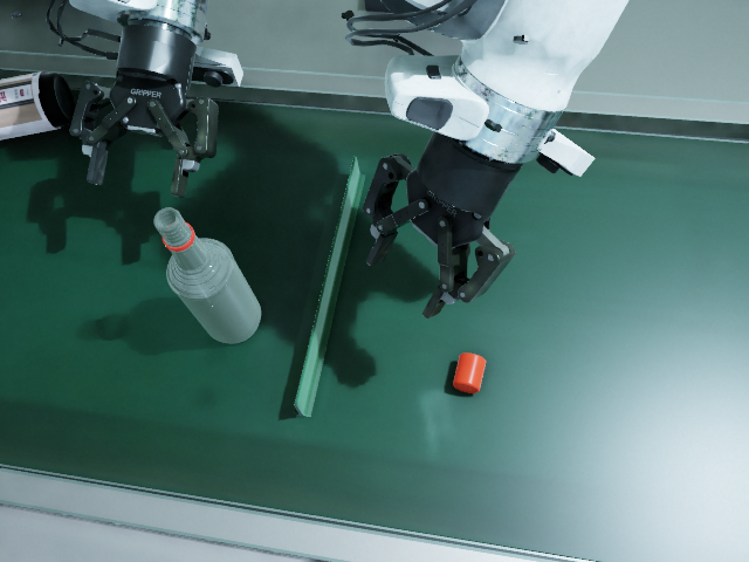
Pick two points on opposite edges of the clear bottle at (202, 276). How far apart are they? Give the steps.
Physical size ≈ 6.8 cm
Endpoints: (178, 296), (231, 252)
Size in the image = √((231 - 178)² + (296 - 252)²) = 69 px
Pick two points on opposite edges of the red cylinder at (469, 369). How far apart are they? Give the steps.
Physical size ≈ 4.2 cm
Endpoints: (465, 391), (473, 353)
Size in the image = √((473 - 465)² + (391 - 353)²) = 39 px
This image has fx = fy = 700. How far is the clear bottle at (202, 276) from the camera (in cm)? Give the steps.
Distance from the camera = focal length × physical size / size in the image = 700 × 6.8 / 69 = 69.0 cm
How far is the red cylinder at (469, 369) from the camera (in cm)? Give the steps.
Distance from the camera = focal length × physical size / size in the image = 700 × 4.2 / 39 = 75.4 cm
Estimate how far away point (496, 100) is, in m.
0.489
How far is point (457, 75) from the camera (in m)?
0.509
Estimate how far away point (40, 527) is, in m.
0.724
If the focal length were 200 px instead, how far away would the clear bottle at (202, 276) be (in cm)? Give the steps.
Distance from the camera = focal length × physical size / size in the image = 200 × 6.8 / 69 = 19.7 cm
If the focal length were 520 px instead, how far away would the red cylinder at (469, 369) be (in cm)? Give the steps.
Distance from the camera = focal length × physical size / size in the image = 520 × 4.2 / 39 = 56.0 cm
